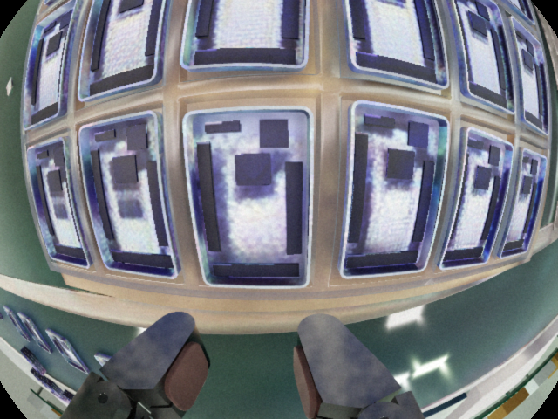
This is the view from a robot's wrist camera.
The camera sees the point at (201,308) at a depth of 6.0 inches.
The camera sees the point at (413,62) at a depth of 3.7 inches.
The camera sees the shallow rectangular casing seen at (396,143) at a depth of 4.4 inches.
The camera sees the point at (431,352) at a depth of 8.1 inches.
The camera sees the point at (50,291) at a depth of 6.8 inches.
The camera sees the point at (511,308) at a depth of 7.9 inches.
